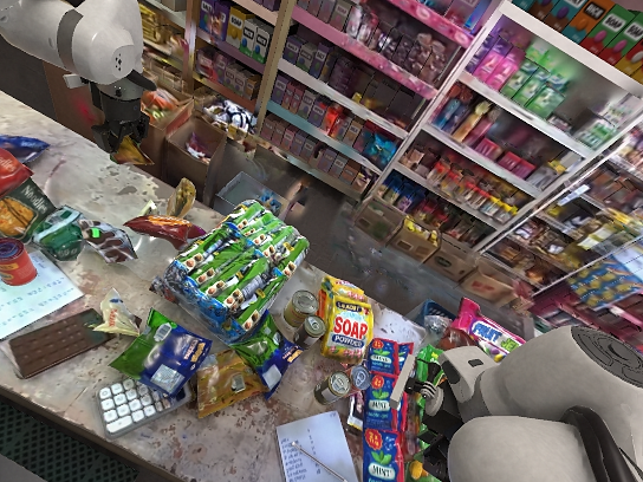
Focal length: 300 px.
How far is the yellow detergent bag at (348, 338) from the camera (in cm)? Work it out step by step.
Actual size ≈ 15.6 cm
Edges: (344, 363), (356, 301)
Size in the image = sqrt((356 - 344)^2 + (363 - 301)^2) = 63 px
Depth = focal length * actual size / size in the image = 300 * 15.6 / 63 = 74.3 cm
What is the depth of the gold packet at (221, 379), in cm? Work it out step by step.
Actual size ≈ 11.8 cm
Edges: (196, 389), (254, 367)
Size in the image = sqrt((254 - 196)^2 + (389 - 367)^2) = 62 px
Depth = focal length * actual size / size in the image = 300 * 11.8 / 62 = 57.1 cm
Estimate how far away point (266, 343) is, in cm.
64.6
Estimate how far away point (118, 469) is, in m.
1.195
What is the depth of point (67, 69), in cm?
50.6
